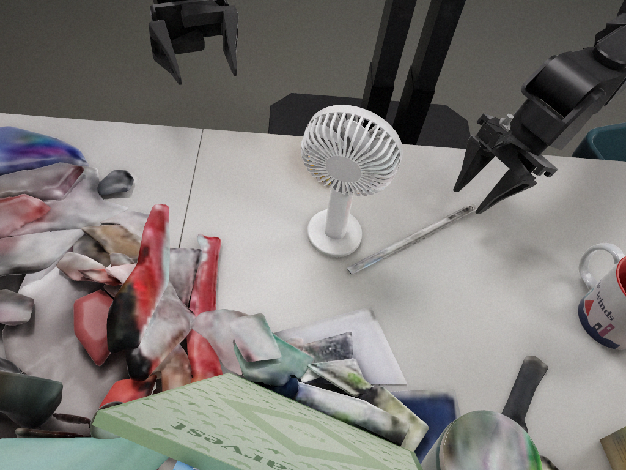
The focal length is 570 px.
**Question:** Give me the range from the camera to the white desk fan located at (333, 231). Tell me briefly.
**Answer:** 721mm.

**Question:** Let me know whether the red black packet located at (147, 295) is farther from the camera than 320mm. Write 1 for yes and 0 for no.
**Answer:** 1

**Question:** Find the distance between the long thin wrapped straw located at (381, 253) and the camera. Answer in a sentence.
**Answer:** The long thin wrapped straw located at (381, 253) sits about 733mm away.

